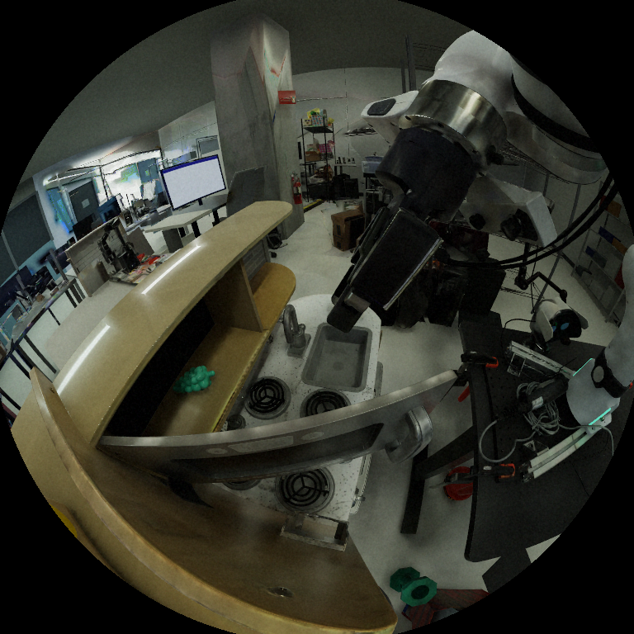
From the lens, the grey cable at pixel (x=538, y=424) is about 27 centimeters away.
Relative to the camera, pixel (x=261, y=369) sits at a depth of 66 centimeters.
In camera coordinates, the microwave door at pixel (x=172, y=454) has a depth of 13 centimeters.
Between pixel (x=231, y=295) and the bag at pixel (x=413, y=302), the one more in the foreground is pixel (x=231, y=295).
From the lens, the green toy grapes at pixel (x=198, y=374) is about 31 centimeters away.
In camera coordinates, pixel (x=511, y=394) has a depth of 35 centimeters.
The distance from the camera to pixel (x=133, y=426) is 25 centimeters.
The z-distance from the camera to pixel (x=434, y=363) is 127 centimeters.
